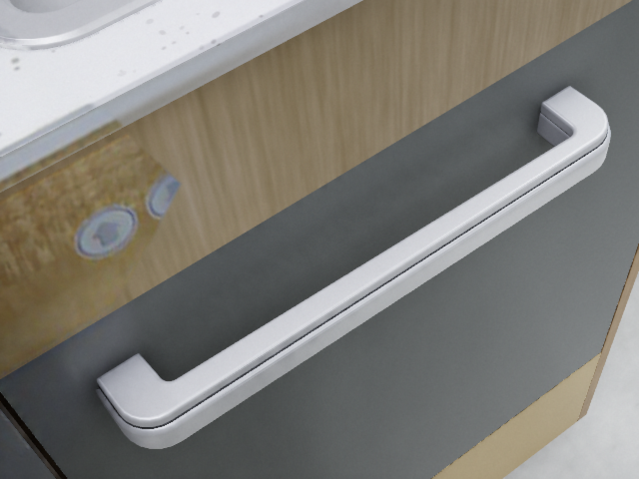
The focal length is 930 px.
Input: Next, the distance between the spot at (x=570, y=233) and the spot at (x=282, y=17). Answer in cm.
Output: Somewhere around 30.4 centimetres.
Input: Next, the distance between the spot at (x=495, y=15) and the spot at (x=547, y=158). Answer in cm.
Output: Somewhere around 7.2 centimetres.
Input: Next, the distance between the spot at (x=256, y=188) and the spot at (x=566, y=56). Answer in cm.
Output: Somewhere around 15.5 centimetres.
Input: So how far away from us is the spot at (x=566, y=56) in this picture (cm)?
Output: Roughly 39.0 centimetres from the viewpoint.
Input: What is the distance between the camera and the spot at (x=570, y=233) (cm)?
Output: 52.2 centimetres, roughly.
